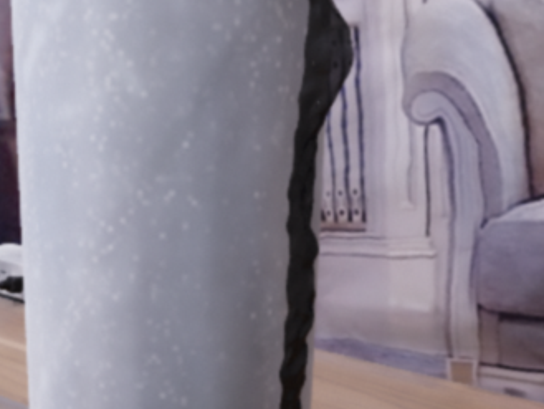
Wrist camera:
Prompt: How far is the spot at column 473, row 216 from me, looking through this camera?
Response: 643mm

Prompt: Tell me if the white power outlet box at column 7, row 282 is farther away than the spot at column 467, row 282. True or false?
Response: true

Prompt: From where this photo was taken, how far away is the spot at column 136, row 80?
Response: 85mm

